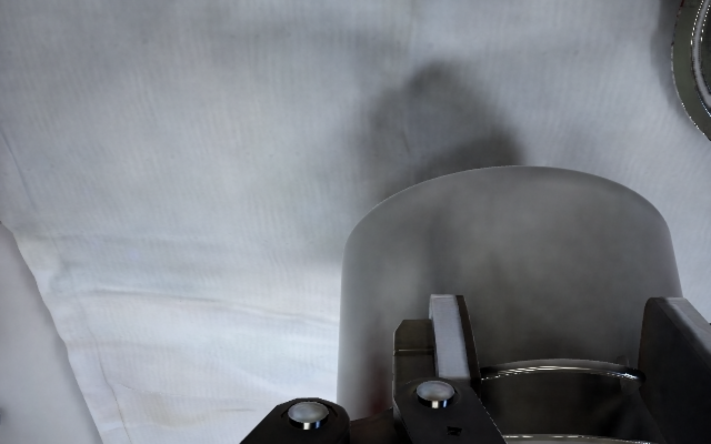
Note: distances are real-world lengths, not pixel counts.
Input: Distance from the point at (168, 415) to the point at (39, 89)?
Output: 17.7cm
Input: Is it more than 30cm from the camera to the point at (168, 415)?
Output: yes
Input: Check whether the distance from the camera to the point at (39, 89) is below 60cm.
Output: yes
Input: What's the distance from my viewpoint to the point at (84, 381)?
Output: 34.9cm
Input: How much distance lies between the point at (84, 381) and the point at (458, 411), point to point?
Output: 27.0cm
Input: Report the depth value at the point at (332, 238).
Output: 28.7cm
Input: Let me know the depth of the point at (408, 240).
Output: 19.5cm
